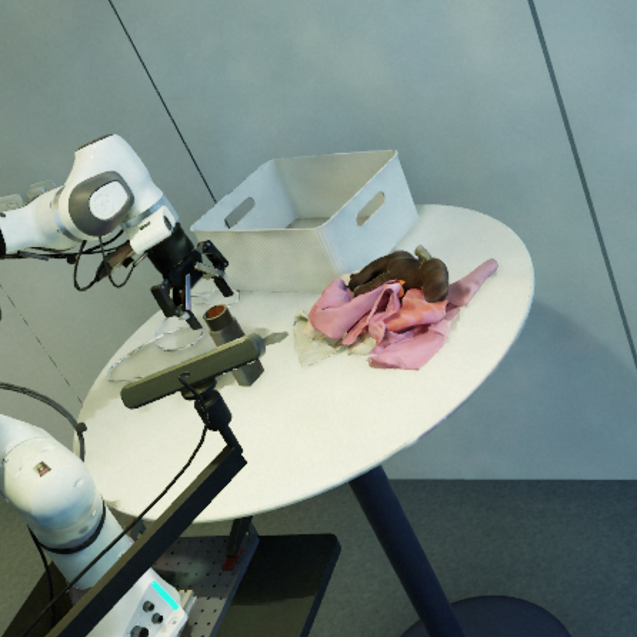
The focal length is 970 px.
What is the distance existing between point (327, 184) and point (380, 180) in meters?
0.25

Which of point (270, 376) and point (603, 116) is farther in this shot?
point (603, 116)

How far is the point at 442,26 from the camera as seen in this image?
2.07 meters

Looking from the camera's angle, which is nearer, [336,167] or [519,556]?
[336,167]

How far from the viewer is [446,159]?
2.27m

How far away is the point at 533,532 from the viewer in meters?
2.67

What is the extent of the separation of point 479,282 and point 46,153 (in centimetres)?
155.0

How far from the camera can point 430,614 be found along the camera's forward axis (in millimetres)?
2165

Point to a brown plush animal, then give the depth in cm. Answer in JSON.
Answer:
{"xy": [430, 277], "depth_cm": 164.0}

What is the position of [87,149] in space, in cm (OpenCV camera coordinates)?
(-35.7, -26.2, 153.4)

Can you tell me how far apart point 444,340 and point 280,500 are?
0.39m

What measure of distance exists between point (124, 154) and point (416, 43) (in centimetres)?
83.3

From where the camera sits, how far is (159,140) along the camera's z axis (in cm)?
258.3

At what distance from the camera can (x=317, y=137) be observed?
2.37m

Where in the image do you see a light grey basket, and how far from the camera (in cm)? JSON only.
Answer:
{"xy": [316, 224], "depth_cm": 219.7}

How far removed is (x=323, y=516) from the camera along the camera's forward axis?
308.1cm

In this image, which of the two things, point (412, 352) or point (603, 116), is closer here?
point (412, 352)

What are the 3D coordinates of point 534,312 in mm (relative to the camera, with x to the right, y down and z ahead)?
(547, -16, 2441)

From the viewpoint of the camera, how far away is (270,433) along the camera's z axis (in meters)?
1.60
